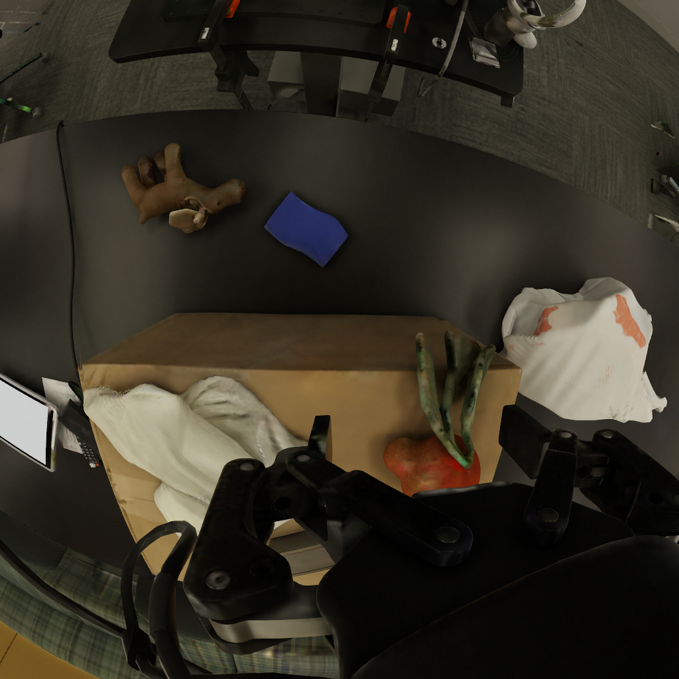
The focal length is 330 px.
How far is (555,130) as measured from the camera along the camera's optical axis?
1.091m

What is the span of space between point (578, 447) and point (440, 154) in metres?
0.521

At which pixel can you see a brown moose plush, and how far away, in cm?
(185,193), 43.2 cm

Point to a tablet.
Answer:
(19,412)

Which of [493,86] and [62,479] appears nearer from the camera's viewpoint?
[493,86]

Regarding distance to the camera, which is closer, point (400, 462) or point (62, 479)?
point (400, 462)

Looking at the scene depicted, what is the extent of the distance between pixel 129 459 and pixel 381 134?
1.869 ft

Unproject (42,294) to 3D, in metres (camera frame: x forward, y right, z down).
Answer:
(0.503, -0.626, -0.096)

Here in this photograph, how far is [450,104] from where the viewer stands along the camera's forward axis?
1.069 meters

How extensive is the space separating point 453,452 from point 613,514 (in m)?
0.182

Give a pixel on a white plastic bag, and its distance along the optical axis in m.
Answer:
(555,349), 0.423 m

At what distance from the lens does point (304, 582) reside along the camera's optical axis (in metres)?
0.373

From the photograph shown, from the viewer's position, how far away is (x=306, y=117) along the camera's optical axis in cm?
45.6

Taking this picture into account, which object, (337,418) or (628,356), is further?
(628,356)

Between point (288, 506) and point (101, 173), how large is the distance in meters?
0.657

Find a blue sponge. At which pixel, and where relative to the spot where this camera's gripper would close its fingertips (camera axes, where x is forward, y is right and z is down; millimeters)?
(313, 231), offset (327, -78, -205)

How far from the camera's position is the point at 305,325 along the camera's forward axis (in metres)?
0.464

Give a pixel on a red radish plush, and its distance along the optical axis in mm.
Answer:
[451, 455], 261 mm

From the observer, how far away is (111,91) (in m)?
0.960

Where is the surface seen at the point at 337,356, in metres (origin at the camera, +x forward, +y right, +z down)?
(0.330, -0.002, 0.017)

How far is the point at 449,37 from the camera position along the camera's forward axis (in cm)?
29.7

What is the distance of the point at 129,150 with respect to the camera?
44.8 cm
